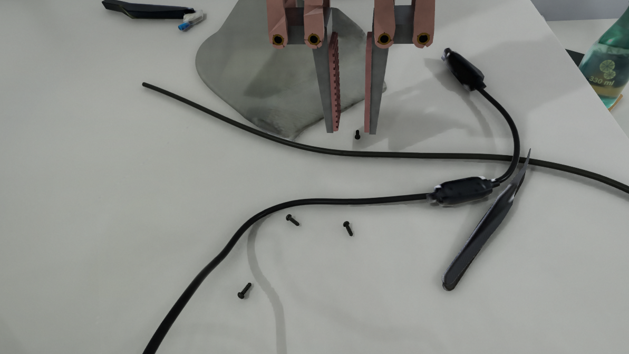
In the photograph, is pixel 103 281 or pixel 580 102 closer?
pixel 103 281

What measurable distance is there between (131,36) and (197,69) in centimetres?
12.5

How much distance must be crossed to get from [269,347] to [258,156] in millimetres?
130

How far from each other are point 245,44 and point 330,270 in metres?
0.26

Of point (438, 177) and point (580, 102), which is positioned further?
point (580, 102)

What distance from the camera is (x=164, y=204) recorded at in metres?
0.24

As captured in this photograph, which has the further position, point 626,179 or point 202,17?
point 202,17

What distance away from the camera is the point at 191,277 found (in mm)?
203

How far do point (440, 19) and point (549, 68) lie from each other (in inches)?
4.67

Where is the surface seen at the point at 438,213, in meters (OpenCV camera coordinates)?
(0.073, 0.022, 0.218)

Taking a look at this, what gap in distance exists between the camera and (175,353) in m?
0.18

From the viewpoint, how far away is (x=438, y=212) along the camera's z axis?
0.718 ft

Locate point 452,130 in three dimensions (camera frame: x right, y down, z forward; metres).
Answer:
(0.098, -0.033, 0.266)

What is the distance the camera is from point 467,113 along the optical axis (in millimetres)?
276

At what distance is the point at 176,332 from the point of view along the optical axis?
183mm

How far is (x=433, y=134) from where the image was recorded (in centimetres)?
26.4

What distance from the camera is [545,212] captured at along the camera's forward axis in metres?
0.21
